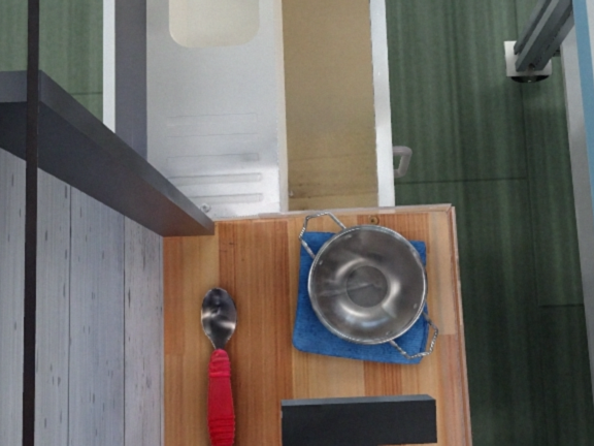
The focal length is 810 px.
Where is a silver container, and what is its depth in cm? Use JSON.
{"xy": [387, 299], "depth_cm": 67.8}
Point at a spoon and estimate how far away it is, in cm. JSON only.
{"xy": [219, 423], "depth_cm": 65.6}
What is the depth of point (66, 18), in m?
1.274
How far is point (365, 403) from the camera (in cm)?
46.9
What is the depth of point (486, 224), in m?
1.220
